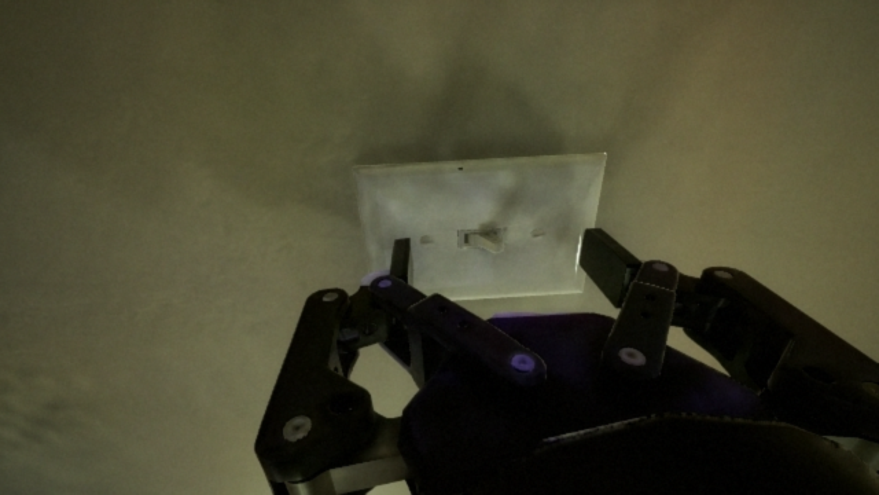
Query: Can you tell which is nearer the fingertips, the spot at pixel (289, 55) or the spot at pixel (824, 244)?
Result: the spot at pixel (289, 55)
Query: By how much should the gripper move forward to bring its tips level with the spot at pixel (162, 347) in millimeters?
Result: about 5mm
Query: Shift needed to aim at the spot at pixel (162, 347), excluding any forward motion in millimeters?
Result: left: 203mm / down: 73mm
